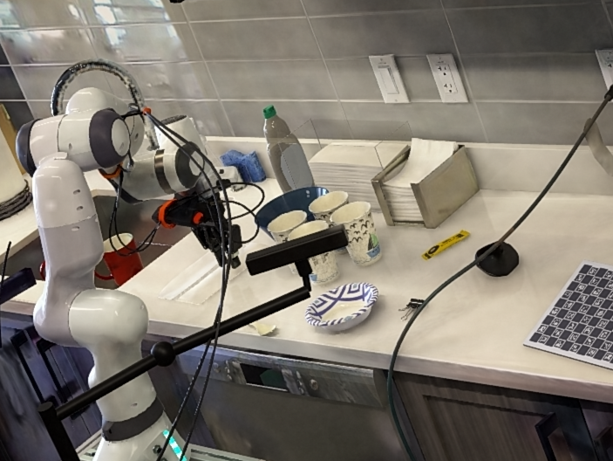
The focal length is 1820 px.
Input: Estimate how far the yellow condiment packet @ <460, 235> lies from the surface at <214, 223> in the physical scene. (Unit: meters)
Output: 0.50 m
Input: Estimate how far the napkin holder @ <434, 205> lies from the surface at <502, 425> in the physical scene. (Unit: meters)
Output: 0.62 m
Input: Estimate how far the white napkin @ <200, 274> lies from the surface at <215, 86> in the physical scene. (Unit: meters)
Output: 0.56 m
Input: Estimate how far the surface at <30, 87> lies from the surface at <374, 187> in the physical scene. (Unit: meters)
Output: 1.40 m
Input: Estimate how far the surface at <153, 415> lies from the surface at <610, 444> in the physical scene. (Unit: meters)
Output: 0.87 m
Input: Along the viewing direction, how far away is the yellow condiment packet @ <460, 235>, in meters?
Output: 3.71 m
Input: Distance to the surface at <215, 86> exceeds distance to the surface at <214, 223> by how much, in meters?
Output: 0.63 m
